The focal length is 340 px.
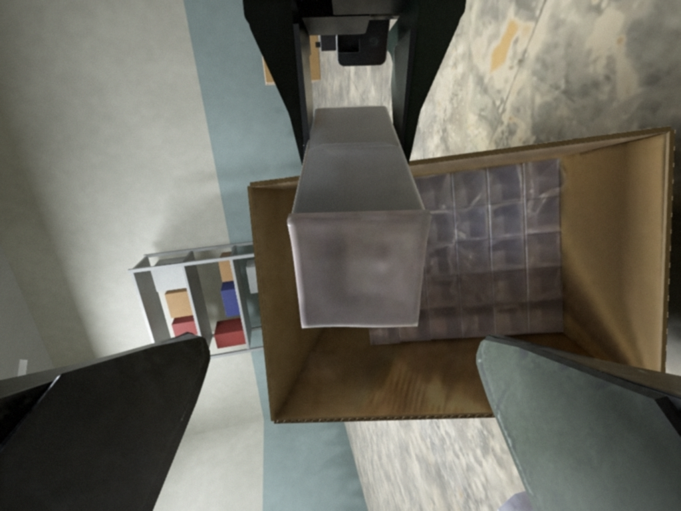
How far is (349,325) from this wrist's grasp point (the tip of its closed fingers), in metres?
0.039

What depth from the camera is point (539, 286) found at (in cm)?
50.2

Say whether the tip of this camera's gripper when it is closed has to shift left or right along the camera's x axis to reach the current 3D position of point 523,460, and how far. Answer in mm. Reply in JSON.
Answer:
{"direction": "right", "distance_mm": 45}

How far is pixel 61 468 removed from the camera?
0.174 ft

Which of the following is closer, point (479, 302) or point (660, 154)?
point (660, 154)

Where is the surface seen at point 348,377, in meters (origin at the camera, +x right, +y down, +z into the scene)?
(0.011, 0.168, 0.464)

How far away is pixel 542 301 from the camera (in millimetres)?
505

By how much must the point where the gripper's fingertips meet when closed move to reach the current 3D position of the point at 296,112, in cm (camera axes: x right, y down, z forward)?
(-2.2, -9.6, 6.9)

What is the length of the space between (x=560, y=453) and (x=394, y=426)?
197.5 cm

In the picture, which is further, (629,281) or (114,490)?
(629,281)

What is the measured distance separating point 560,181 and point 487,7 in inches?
17.31

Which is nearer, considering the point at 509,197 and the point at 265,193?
the point at 265,193

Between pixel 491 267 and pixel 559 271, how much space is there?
0.310ft

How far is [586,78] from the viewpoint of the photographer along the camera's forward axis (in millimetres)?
486

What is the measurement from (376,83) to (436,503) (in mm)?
1701

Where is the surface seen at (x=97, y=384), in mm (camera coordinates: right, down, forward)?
(-43, 23, 60)

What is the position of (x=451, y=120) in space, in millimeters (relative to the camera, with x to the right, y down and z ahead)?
(282, -343, 856)

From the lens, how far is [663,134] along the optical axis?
0.939 ft

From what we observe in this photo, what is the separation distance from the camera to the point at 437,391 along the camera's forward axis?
1.321ft

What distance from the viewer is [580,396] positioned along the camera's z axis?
61mm

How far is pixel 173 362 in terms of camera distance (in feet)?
0.284

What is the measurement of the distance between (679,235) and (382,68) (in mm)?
1152

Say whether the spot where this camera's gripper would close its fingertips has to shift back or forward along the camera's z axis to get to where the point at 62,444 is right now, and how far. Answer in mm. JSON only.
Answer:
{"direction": "back", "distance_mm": 50}

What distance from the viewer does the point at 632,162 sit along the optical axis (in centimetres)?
32.7

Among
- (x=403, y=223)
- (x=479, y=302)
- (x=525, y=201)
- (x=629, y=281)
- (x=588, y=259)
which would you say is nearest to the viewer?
(x=403, y=223)

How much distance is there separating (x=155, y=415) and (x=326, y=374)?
42.3 centimetres

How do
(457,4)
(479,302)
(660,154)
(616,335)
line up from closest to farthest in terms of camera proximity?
(457,4) → (660,154) → (616,335) → (479,302)
